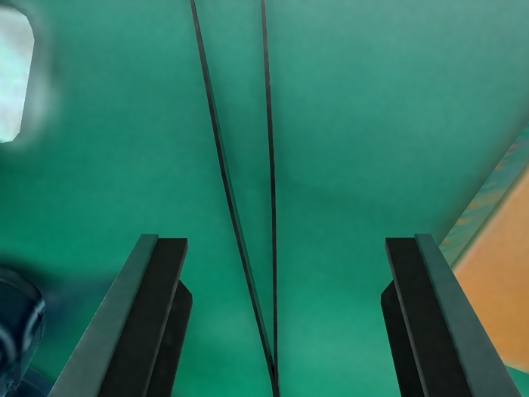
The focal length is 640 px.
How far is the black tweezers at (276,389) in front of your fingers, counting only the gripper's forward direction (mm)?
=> 59 millimeters
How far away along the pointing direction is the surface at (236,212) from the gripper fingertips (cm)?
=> 5.6 centimeters
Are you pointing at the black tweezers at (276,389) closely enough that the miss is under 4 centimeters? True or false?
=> false
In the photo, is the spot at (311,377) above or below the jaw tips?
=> below
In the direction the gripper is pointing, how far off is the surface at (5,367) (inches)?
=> 1.1 inches
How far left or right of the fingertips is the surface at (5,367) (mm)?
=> left 98 millimeters
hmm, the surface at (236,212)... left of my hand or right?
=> left
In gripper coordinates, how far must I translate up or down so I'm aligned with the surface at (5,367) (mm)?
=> down 58 millimeters
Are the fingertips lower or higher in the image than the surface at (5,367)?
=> higher
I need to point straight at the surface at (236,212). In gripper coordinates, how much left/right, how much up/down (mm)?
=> left 18 millimeters, down 12 millimeters
